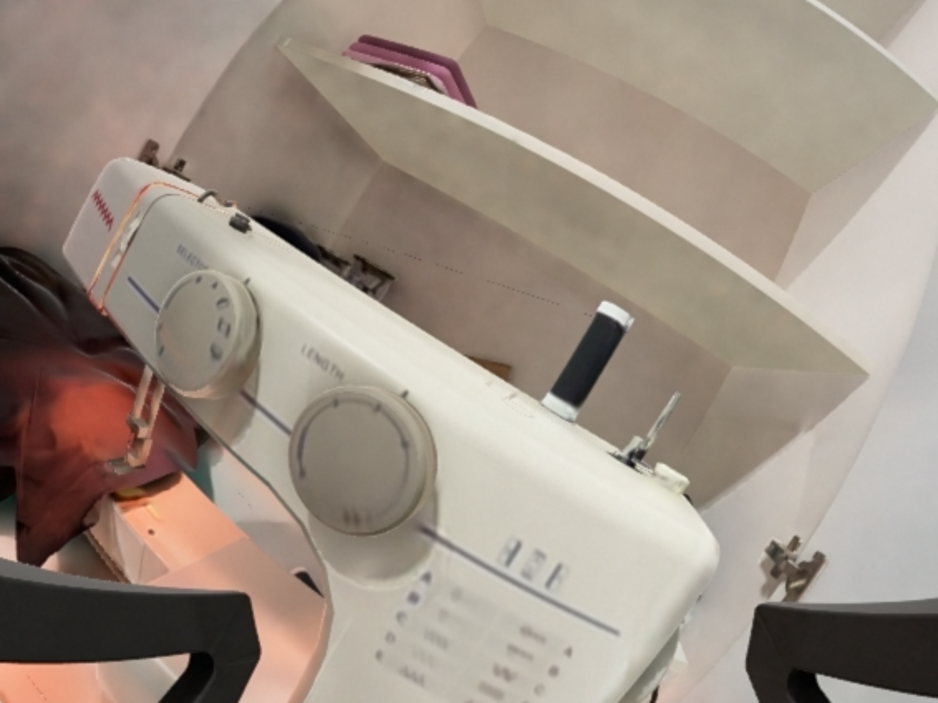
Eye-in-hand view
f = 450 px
Query: How would you describe where the black thread spool at pixel 574,388 is, relative to the fingers, on all three gripper axes?
1) right: 1 inch, up: 2 inches, forward: 6 inches 2) right: 1 inch, down: 2 inches, forward: 6 inches 3) left: 1 inch, down: 2 inches, forward: 6 inches 4) left: 1 inch, up: 2 inches, forward: 6 inches
Result: 1
Query: Check whether the end effector's approach axis comes within 0.9 inches of the white sewing machine at pixel 449,665.
1) Yes 2) No
Result: 2
Query: How far is point 360,539 from the end effector fingertips in inches? A rough figure will do.
Result: 3 inches
Query: Give the along-axis distance from the fingertip plane to point 357,526. (Unit: inches) A rough figure will do.
Result: 2 inches
